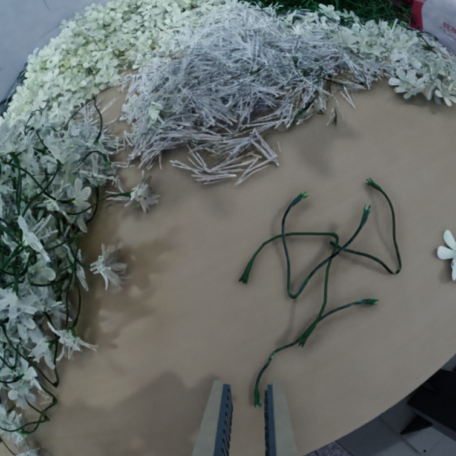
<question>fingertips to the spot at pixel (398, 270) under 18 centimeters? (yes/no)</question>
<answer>yes</answer>
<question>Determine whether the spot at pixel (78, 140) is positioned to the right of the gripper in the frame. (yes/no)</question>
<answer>no</answer>
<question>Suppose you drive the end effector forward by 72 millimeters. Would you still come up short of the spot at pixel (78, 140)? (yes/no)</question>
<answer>yes</answer>
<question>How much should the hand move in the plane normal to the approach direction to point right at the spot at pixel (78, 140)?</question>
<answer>15.0 centimeters left; 12.8 centimeters up</answer>
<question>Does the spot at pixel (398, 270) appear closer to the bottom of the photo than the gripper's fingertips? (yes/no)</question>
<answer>no</answer>
